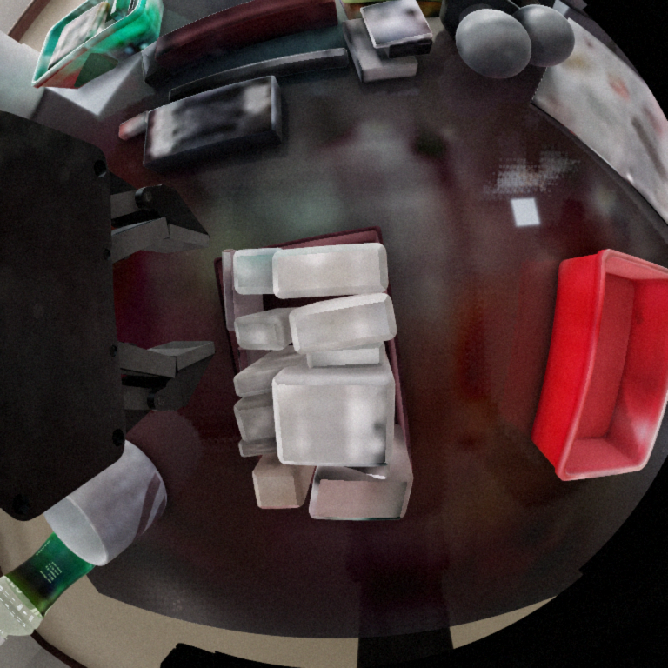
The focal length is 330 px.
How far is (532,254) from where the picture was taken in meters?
0.194

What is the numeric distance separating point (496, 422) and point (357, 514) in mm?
129

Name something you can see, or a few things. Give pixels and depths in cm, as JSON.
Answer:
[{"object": "red box", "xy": [597, 305], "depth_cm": 14.2}, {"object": "gray handheld microphone", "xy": [474, 37], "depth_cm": 13.1}, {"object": "rectangular case", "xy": [195, 137], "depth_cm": 18.2}]

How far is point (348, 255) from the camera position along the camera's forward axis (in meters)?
0.131

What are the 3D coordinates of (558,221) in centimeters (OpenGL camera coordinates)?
(16.3, 8.2, -18.8)

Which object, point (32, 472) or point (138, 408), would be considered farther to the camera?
point (138, 408)

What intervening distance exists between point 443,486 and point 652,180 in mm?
324

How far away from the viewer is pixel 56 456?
0.047 metres

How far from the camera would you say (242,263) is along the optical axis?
145 millimetres

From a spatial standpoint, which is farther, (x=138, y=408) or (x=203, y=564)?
(x=203, y=564)

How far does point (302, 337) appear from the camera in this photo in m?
0.138

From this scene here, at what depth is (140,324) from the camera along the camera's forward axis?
9.01 inches

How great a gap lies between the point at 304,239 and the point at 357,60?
142 millimetres

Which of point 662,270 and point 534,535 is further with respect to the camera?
point 534,535

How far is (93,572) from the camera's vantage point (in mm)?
302

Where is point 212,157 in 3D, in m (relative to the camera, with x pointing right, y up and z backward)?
(-0.088, 0.128, -0.202)

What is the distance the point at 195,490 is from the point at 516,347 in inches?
11.18

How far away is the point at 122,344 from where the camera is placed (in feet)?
0.289
